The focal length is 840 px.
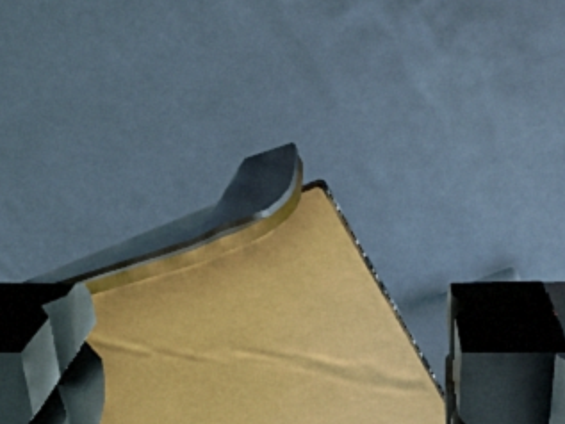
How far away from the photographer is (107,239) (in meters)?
0.326

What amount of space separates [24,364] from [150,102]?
22.8cm

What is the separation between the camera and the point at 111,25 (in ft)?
0.936

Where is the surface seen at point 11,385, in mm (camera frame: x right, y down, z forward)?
(-24, 15, 77)

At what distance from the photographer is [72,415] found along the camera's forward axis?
8.9 cm

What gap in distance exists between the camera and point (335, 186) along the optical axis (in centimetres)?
30.4

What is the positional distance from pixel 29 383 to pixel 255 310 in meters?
0.063

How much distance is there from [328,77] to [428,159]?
0.046 meters

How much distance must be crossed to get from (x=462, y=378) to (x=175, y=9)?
0.229 m

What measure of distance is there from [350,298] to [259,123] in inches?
6.69

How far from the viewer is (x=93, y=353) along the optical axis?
0.095m

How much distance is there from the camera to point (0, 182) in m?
0.319

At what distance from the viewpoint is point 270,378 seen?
0.471 ft

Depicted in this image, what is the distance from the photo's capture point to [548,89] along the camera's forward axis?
277 millimetres

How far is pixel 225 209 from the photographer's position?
0.376ft

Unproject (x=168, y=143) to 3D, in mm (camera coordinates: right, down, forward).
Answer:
(-40, -24, 304)

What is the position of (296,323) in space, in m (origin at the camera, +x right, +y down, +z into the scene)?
(0.002, 0.018, 0.137)
